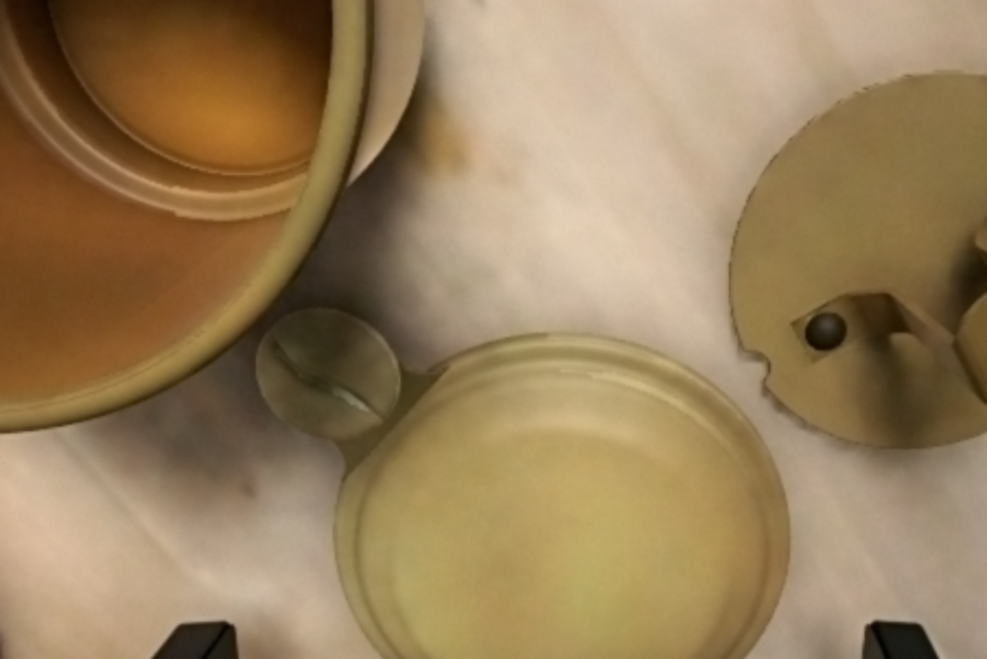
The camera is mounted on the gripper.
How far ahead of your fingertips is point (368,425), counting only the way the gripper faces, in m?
0.006 meters from the fingertips.
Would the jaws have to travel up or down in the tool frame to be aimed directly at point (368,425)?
In the gripper's own frame, the vertical direction toward point (368,425) is up.
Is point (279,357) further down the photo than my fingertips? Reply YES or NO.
NO.
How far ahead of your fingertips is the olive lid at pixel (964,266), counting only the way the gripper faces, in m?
0.009 meters from the fingertips.
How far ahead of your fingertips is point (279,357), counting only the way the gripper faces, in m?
0.005 meters from the fingertips.
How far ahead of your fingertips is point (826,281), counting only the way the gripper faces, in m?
0.009 meters from the fingertips.
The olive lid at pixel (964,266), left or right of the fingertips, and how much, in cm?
6.1 centimeters to the right to line up with the olive lid at pixel (964,266).
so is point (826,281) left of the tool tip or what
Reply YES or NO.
NO
